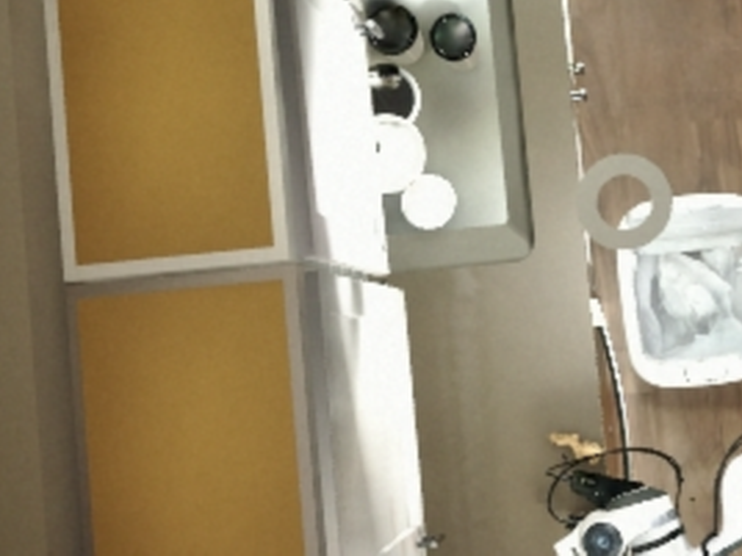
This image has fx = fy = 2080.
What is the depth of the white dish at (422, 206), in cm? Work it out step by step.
Actual size ≈ 11.0 cm
Edges: (427, 174), (427, 228)
Size in pixels = 228 - 174 = 54 px
Distance = focal length × actual size / size in pixels = 2080 × 11.0 / 54 = 423.7 cm
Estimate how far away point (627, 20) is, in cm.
496.9
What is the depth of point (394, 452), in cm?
334.2
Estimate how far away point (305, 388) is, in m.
2.65
